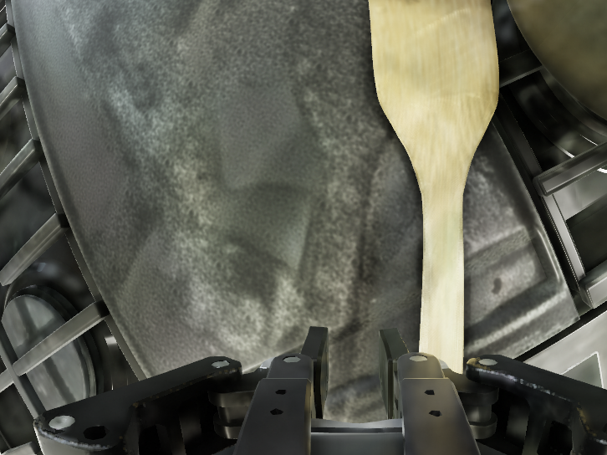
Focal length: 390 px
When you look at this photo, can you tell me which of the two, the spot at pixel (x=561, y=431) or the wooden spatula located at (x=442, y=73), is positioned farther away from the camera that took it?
wooden spatula located at (x=442, y=73)
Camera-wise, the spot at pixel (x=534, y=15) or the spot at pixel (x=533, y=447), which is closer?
spot at pixel (x=533, y=447)
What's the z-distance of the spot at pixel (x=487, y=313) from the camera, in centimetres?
17.5
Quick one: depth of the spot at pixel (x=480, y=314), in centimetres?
17.6
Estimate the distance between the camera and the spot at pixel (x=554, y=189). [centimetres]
16.0
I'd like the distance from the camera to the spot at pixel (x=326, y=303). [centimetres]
18.5
